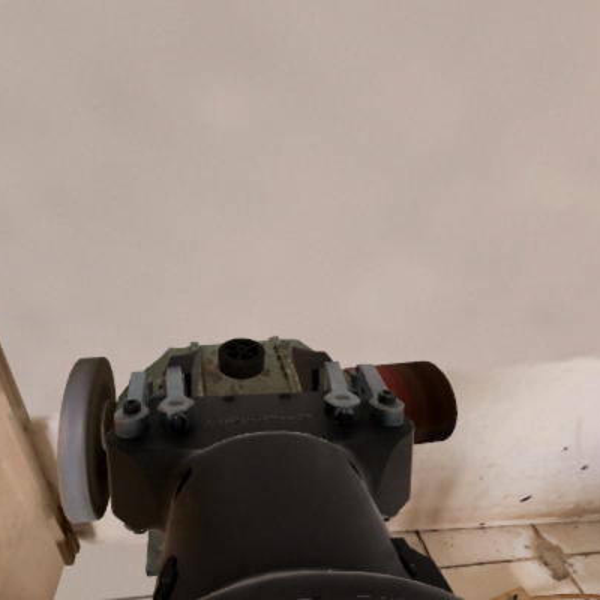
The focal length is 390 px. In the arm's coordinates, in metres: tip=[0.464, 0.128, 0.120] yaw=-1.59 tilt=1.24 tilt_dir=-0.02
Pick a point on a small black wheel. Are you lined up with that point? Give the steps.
Small black wheel: at (246, 363)
Spot straight below the gripper: (249, 555)
Error right in the picture: about 0.004 m
Error up in the picture: about 0.063 m
Picture right, in the arm's axes = (cos(yaw), sin(yaw)) = (cos(-1.59), sin(-1.59)) = (-0.019, -1.000)
Picture up, in the arm's axes = (-sin(yaw), cos(yaw)) = (1.000, -0.019)
Move = error right * picture right + error up * picture up = 0.004 * (-0.019, -1.000) + 0.063 * (1.000, -0.019) = (0.063, -0.005) m
New position = tip + move = (0.464, 0.128) + (0.063, -0.005) = (0.527, 0.123) m
Distance to move = sqrt(0.063^2 + (-0.005)^2) = 0.063 m
Lined up (within 0.02 m)? 0.063 >= 0.02, so no
